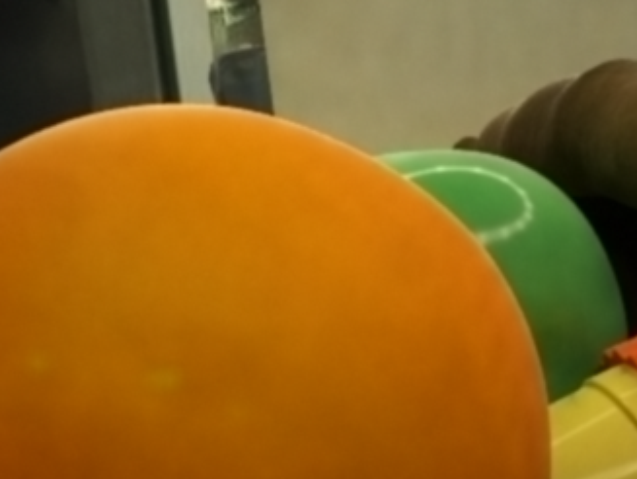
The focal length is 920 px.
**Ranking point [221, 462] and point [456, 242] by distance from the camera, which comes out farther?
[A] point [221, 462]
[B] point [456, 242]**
B

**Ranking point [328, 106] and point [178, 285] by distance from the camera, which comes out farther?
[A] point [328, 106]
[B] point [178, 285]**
A

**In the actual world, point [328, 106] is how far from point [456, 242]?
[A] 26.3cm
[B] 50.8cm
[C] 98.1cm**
B

